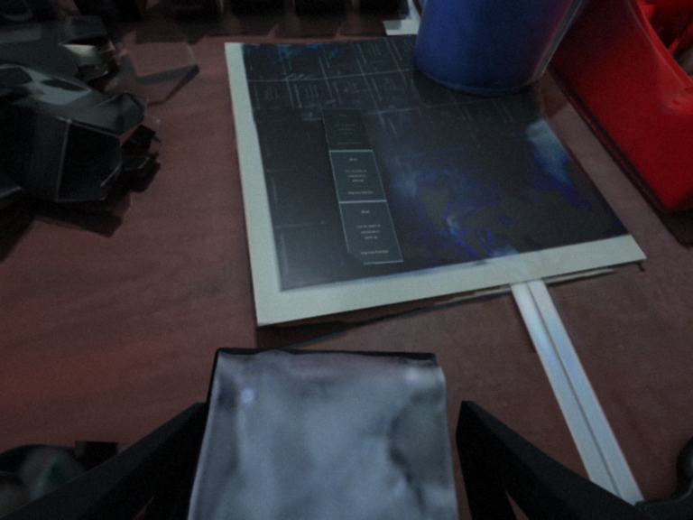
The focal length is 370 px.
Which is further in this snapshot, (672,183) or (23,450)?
(672,183)

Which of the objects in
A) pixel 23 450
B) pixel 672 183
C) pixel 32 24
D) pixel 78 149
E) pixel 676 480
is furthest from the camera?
pixel 32 24

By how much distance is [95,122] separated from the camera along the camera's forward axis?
201mm

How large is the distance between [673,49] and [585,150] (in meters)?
0.068

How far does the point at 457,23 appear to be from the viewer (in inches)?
9.64

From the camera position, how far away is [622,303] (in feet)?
0.650

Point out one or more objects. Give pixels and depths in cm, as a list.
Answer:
- dark printed sheet [368,217]: 21.1 cm
- dark rectangular sheet [475,217]: 22.0 cm

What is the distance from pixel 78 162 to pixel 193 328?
11.1 centimetres

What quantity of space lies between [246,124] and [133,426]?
0.178 m

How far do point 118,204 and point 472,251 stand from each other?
0.676ft

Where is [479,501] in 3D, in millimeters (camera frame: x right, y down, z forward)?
(32, 58, 89)

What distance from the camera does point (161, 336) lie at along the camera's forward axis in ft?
0.591

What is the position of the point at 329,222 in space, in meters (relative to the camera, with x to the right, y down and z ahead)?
(-0.009, -0.021, 0.206)

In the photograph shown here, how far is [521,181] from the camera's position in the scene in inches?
9.26

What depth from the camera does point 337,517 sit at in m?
0.060

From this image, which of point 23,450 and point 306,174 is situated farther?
point 306,174

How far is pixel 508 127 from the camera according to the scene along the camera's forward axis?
25.9 cm

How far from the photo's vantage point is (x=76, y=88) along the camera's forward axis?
21.5 centimetres
